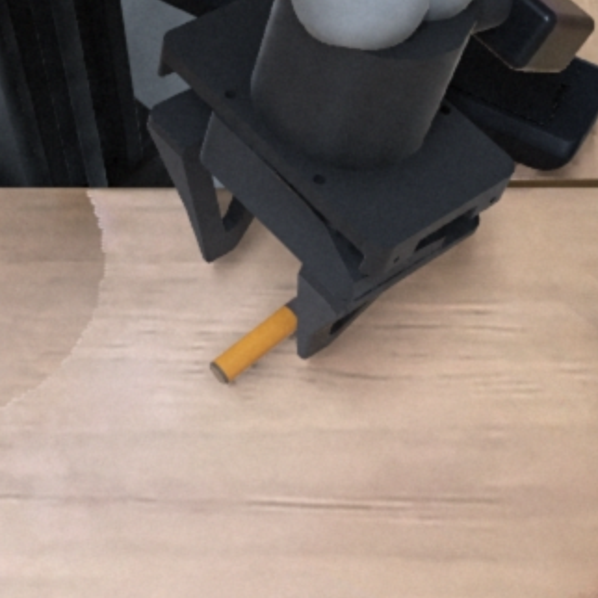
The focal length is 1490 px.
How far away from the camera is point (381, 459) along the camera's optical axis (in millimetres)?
546

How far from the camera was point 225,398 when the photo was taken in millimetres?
556

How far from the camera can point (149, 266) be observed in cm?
58.1

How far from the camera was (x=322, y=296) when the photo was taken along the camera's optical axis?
1.501 ft

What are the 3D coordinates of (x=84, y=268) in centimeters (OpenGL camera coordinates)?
(-8.4, 1.2, -58.0)

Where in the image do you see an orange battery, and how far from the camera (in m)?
(236, 364), 0.552 m

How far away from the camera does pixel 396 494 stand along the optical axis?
540 mm

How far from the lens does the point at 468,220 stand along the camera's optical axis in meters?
0.49

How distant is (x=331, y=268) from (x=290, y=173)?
0.03 meters

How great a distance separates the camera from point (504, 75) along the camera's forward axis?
23.51 inches

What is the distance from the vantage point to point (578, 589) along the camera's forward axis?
1.722ft

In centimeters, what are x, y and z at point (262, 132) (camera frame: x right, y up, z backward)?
(-1.1, 5.0, -44.9)
